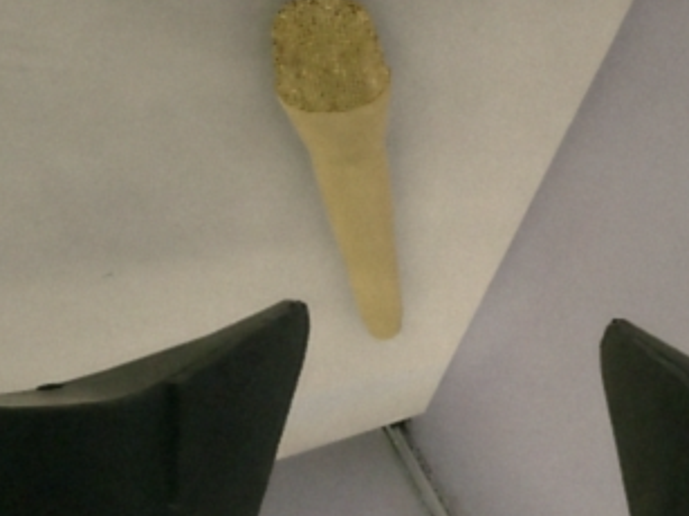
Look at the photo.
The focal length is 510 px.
Point <68, 458> and the gold microphone at <355, 191> are 200 millimeters apart.
The depth of point <124, 512> is 82 millimeters.
Straight-line distance, point <414, 218> to point <194, 90>: 156 millimeters.
Given point <79, 1> and point <194, 90>, the farther one from the lens is point <194, 90>.
The gold microphone at <355, 191> lies at roughly 258 millimeters from the camera.
